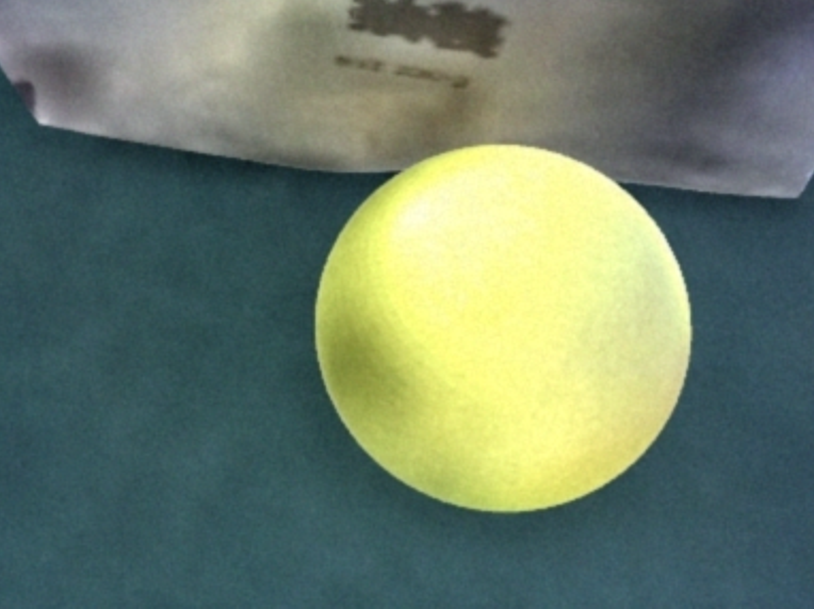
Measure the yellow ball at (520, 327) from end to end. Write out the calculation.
Real size ≈ 5.9 cm
Opposite edges: (315, 327), (690, 327)
Apparent size = 690 - 315 = 375 px
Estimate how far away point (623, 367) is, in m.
0.102
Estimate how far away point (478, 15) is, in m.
0.143
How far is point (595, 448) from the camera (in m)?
0.106
